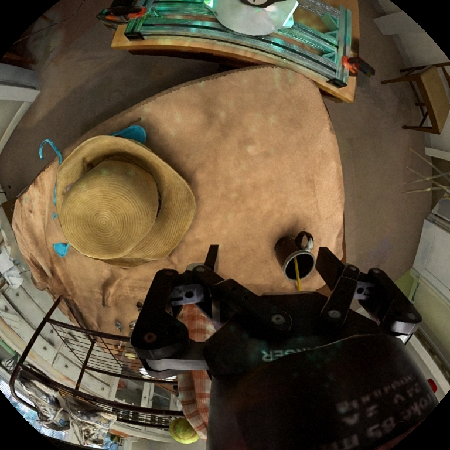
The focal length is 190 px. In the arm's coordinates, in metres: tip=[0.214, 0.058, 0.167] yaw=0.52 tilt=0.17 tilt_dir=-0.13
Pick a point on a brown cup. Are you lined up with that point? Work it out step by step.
Brown cup: at (282, 252)
Where the gripper would land: (233, 188)
Gap right in the image ≈ 0.103 m
Gap up in the image ≈ -0.124 m
Image right, in the arm's axes = (cos(yaw), sin(yaw)) = (cos(0.52), sin(0.52)) = (0.868, 0.497)
Image up, in the arm's axes = (-sin(yaw), cos(yaw)) = (-0.497, 0.868)
Move = gap right · image right + gap up · image up = 0.103 · (0.868, 0.497) + (-0.124) · (-0.497, 0.868) = (0.151, -0.056) m
Target = tip + move = (0.214, 0.058) + (0.151, -0.056) = (0.365, 0.002) m
Distance to move = √(0.151² + (-0.056)²) = 0.161 m
Lined up (within 0.02 m)? 0.161 ≥ 0.02, so no
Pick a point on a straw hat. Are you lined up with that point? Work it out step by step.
Straw hat: at (118, 227)
Where the gripper would land: (233, 188)
Gap right in the image ≈ -0.202 m
Gap up in the image ≈ -0.031 m
Image right, in the arm's axes = (cos(yaw), sin(yaw)) = (cos(0.52), sin(0.52)) = (0.868, 0.497)
Image up, in the arm's axes = (-sin(yaw), cos(yaw)) = (-0.497, 0.868)
Move = gap right · image right + gap up · image up = -0.202 · (0.868, 0.497) + (-0.031) · (-0.497, 0.868) = (-0.160, -0.127) m
Target = tip + move = (0.214, 0.058) + (-0.160, -0.127) = (0.054, -0.069) m
Distance to move = √((-0.160)² + (-0.127)²) = 0.204 m
Lined up (within 0.02 m)? 0.204 ≥ 0.02, so no
